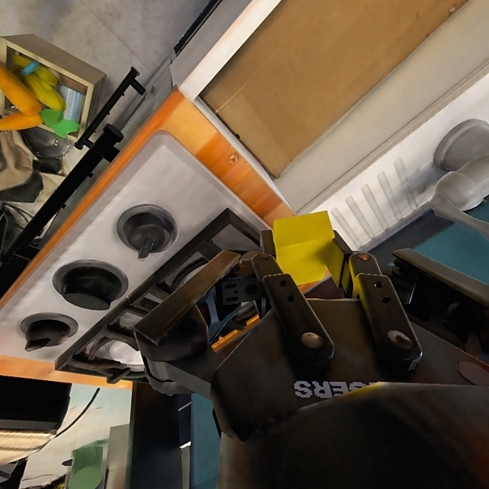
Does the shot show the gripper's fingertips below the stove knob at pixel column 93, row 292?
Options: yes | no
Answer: no
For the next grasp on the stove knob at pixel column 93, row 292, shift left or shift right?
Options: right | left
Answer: left
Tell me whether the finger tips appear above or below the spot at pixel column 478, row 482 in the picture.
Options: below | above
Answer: above
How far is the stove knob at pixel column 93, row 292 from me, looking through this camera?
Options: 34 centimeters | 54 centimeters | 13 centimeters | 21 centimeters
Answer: 21 centimeters
